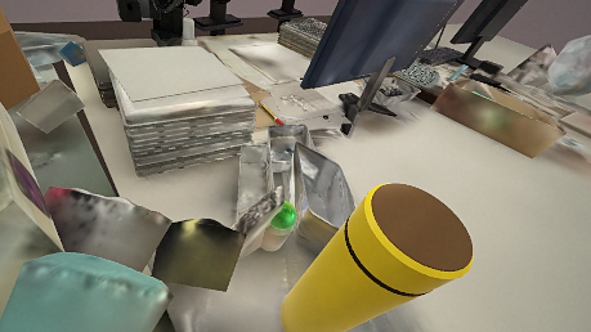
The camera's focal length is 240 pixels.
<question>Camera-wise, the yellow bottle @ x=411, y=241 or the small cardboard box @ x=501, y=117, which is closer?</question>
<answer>The yellow bottle.</answer>
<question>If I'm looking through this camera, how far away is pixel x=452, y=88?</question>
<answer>~80.4 cm.</answer>
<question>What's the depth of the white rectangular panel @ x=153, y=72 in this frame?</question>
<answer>~38.2 cm.</answer>
